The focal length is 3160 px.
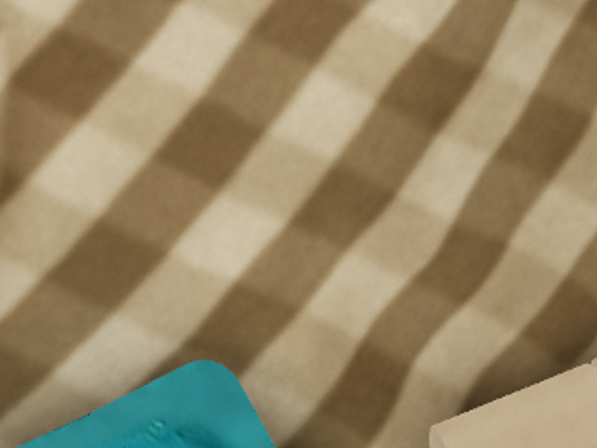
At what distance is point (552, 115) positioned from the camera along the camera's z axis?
1.268 ft

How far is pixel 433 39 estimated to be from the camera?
0.390 meters

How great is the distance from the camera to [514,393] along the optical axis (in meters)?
0.371

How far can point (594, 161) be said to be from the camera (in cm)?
38.7

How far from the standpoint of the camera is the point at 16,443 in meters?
0.372

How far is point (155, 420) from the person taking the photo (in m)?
0.371

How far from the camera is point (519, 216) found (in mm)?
388

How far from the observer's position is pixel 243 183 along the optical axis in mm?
387

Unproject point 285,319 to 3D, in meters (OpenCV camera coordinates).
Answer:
(-0.002, 0.012, 0.388)

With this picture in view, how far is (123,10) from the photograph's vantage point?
37.8 centimetres
